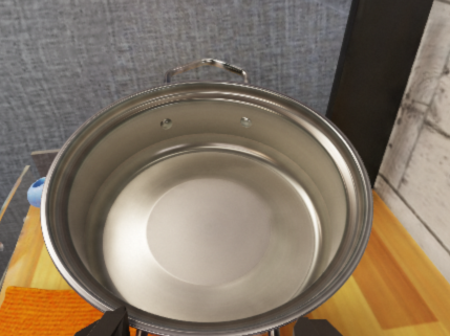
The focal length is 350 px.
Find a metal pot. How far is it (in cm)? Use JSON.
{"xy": [230, 246], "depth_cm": 12.6}
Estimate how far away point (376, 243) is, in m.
0.211
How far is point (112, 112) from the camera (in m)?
0.127
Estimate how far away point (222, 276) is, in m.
0.119
